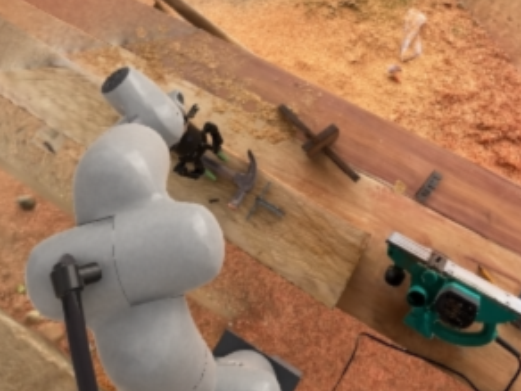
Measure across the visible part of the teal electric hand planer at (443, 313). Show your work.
Actual size ≈ 16.9 cm
Endpoints: (429, 339), (468, 271)
Size in the image = √((468 − 429)² + (339 − 271)²) = 78 px
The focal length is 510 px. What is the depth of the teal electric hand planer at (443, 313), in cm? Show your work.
Distance = focal length × actual size / size in the image = 510 × 16.9 / 78 = 110.5 cm
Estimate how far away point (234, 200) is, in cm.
117.1
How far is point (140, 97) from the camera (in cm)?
91.8
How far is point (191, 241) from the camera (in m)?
0.565
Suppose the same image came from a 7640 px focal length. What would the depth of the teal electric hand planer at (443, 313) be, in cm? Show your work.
Distance = focal length × actual size / size in the image = 7640 × 16.9 / 78 = 1655.3 cm
